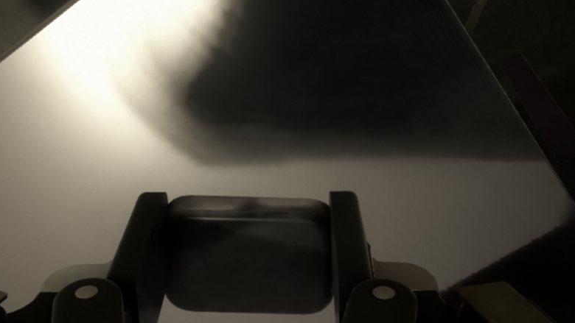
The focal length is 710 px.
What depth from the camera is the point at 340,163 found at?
0.793ft

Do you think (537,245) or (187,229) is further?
(537,245)

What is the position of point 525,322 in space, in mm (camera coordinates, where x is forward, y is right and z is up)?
(115, 39, -26)

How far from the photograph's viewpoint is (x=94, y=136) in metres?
0.24

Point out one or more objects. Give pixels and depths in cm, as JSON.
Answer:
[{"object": "small rounded block", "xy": [276, 240], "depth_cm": 16.4}]

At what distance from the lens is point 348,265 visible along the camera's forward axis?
0.14 m

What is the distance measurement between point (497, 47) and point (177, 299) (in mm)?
1142

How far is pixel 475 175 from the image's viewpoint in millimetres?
243

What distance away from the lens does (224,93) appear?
22.9cm

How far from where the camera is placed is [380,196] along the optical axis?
24.8 centimetres

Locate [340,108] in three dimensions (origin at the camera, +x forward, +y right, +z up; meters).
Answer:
(0.231, 0.017, 0.017)

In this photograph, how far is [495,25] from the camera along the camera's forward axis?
1.20 metres

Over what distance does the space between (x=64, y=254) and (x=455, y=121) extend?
15.0 centimetres

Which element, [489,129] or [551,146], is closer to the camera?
[489,129]

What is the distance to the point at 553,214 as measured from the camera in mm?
250

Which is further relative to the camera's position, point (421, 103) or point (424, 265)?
point (424, 265)

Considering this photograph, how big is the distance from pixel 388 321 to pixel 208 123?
0.13 m

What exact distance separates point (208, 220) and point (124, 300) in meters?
0.03
